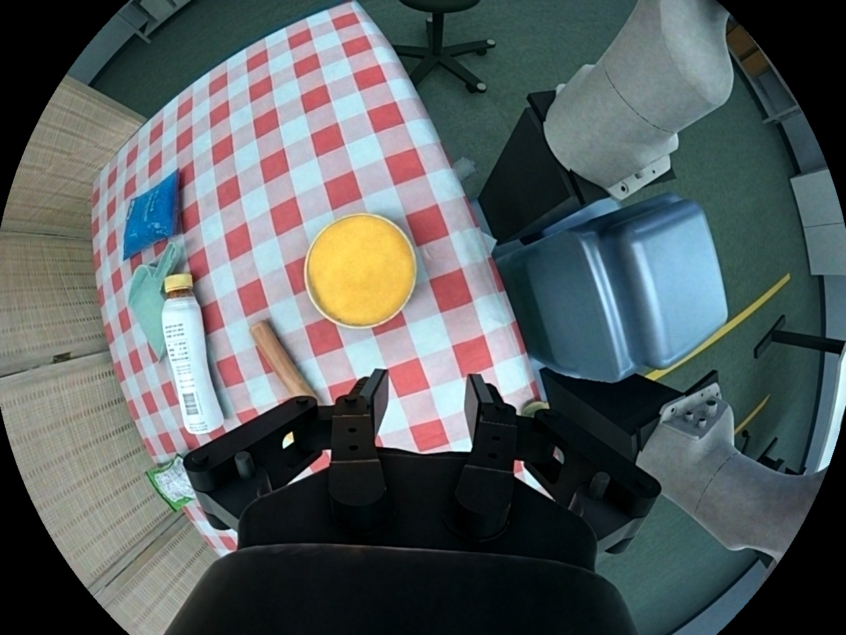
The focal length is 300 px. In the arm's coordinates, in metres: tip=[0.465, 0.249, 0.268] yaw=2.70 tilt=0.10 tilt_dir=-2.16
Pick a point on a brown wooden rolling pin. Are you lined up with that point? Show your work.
Brown wooden rolling pin: pixel (281, 358)
Spot straight below the gripper: (427, 337)
Offset right in the image ~ -0.173 m
Offset up in the image ~ -0.032 m
Image right, in the arm's axes = (cos(yaw), sin(yaw)) = (cos(2.70), sin(2.70)) = (-0.904, 0.427)
Image up, in the arm's axes = (-sin(yaw), cos(yaw)) = (-0.427, -0.904)
Move = offset right * image right + offset up * image up = -0.173 * (-0.904, 0.427) + (-0.032) * (-0.427, -0.904) = (0.170, -0.045) m
Target = tip + move = (0.465, 0.249) + (0.170, -0.045) = (0.635, 0.204) m
Length of the move = sqrt(0.170**2 + (-0.045)**2) = 0.176 m
Lined up (within 0.02 m)? 0.176 >= 0.02, so no
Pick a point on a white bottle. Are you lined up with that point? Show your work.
White bottle: pixel (186, 316)
Spot straight below the gripper: (427, 337)
Offset right in the image ~ -0.311 m
Offset up in the image ~ 0.014 m
Image right, in the arm's axes = (cos(yaw), sin(yaw)) = (cos(2.70), sin(2.70)) = (-0.904, 0.427)
Image up, in the arm's axes = (-sin(yaw), cos(yaw)) = (-0.427, -0.904)
Move = offset right * image right + offset up * image up = -0.311 * (-0.904, 0.427) + 0.014 * (-0.427, -0.904) = (0.275, -0.145) m
Target = tip + move = (0.465, 0.249) + (0.275, -0.145) = (0.740, 0.104) m
Length of the move = sqrt(0.275**2 + (-0.145)**2) = 0.311 m
Lined up (within 0.02 m)? 0.311 >= 0.02, so no
